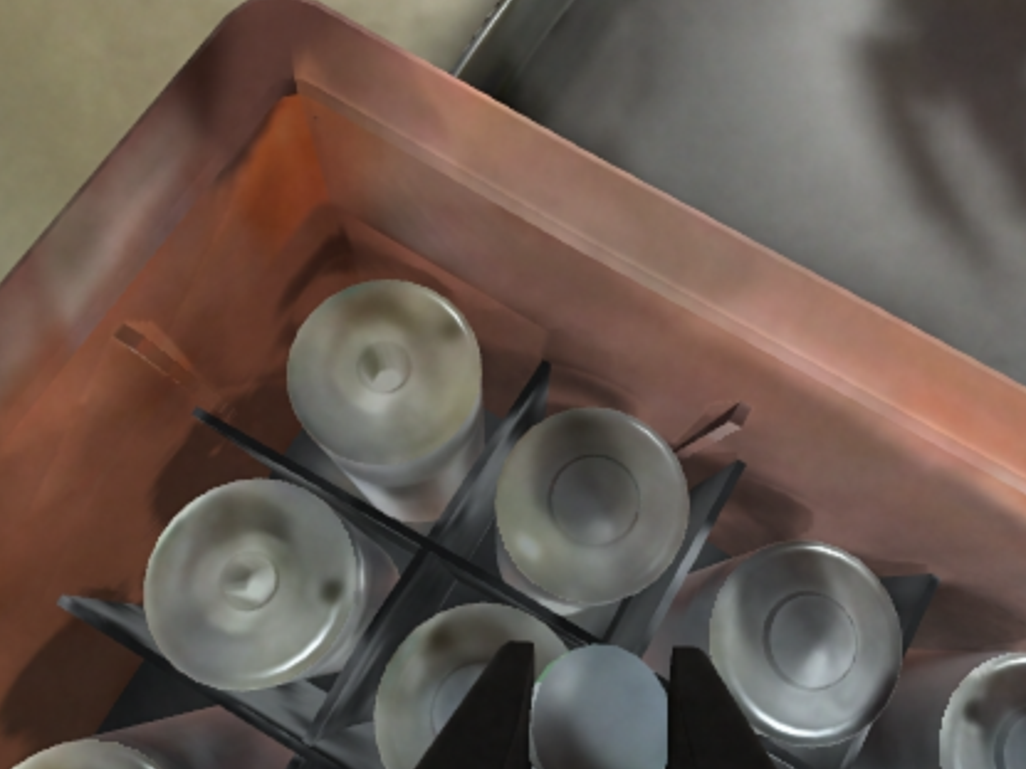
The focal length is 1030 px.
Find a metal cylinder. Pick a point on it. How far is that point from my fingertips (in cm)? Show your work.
Where the fingertips would meet: at (601, 689), depth ≈ 10.8 cm
Metal cylinder: at (384, 364), depth ≈ 19.0 cm
Forward = object depth - fingertip depth = 19.0 - 10.8 = 8.2 cm
Right of the fingertips ≈ -4.1 cm
Down from the fingertips ≈ -3.0 cm
Total distance = √(forward² + right² + down²) = √(8.2² + (-4.1)² + (-3.0)²) = 9.6 cm
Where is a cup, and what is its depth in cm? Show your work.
Position in the image: (577, 552)
Opposite edges: (592, 408), (592, 607)
Apparent size = 607 - 408 = 199 px
True size ≈ 3.4 cm
Distance from the camera = focal length × true size / apparent size = 1030 × 3.4 / 199 = 17.6 cm
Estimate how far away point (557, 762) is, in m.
0.101
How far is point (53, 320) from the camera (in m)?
0.145
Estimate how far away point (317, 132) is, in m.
0.171
